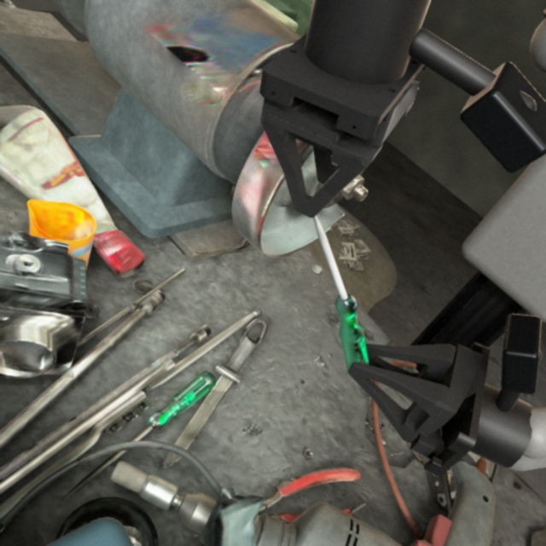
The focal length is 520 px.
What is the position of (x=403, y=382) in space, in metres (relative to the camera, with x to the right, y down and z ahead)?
(0.105, 0.088, 0.417)

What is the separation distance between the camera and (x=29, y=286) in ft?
1.355

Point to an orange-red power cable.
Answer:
(375, 421)

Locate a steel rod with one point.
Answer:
(165,367)

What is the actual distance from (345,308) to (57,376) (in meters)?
0.273

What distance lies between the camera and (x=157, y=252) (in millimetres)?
647

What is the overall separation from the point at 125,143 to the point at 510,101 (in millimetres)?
508

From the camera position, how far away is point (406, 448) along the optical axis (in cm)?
63.5

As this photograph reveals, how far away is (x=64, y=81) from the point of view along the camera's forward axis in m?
0.810

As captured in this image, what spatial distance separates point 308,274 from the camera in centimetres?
73.9

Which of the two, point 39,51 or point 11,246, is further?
point 39,51

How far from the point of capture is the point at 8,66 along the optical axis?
81.3cm

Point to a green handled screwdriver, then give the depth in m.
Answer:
[347,328], 0.423 m

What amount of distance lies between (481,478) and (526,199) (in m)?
0.380

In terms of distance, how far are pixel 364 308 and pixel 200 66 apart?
1858 millimetres

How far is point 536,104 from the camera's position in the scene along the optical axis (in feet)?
0.859

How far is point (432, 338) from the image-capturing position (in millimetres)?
968

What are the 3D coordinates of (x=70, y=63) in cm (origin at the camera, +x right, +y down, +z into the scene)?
(-33.5, -34.6, 86.2)

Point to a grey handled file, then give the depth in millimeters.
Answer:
(206, 410), 513 millimeters

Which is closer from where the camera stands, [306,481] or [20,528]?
[20,528]

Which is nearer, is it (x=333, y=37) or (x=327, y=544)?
(x=333, y=37)
